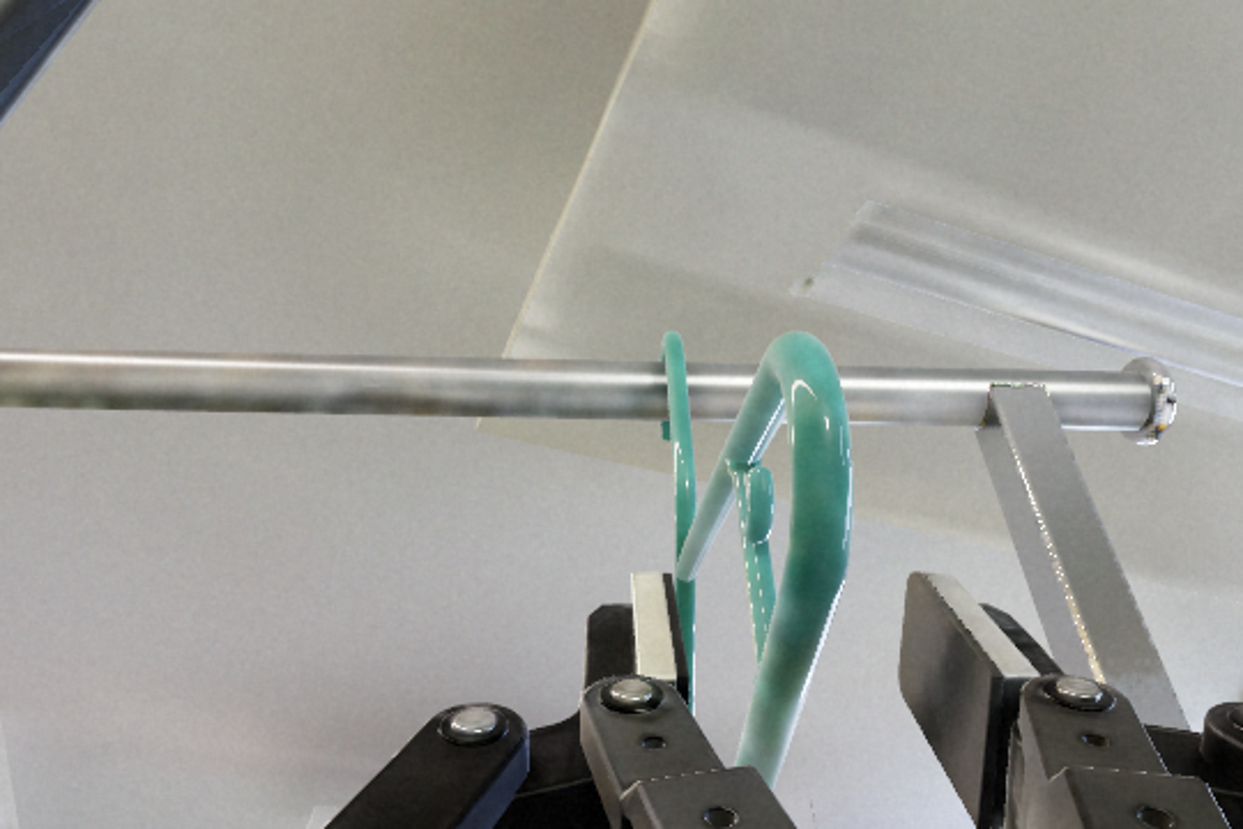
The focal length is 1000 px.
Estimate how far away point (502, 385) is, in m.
0.412
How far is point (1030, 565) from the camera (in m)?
0.380
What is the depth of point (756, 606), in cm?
18.6
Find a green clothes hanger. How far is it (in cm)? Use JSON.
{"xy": [811, 558], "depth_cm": 13.8}
